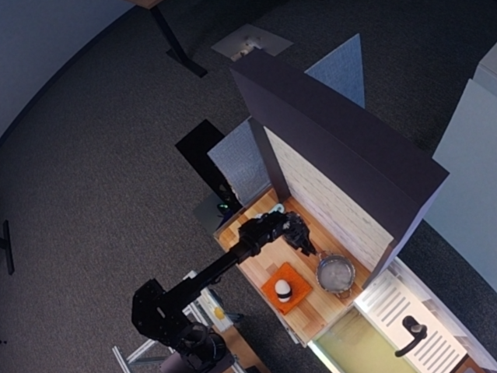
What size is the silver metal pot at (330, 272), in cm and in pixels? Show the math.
Actual span ≈ 9.7 cm
Edges: (331, 292), (339, 254)
Span in pixels = sqrt((339 - 331)^2 + (292 - 254)^2) = 39 px
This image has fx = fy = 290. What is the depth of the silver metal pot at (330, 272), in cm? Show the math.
Distance from the camera = focal length * actual span / span in pixels = 290 * 9.7 / 39 = 72.1 cm
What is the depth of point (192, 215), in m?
1.523
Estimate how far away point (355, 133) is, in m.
0.309
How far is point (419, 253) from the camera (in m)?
1.152
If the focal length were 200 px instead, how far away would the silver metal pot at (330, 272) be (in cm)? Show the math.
Distance from the camera = focal length * actual span / span in pixels = 200 * 9.7 / 39 = 49.7 cm
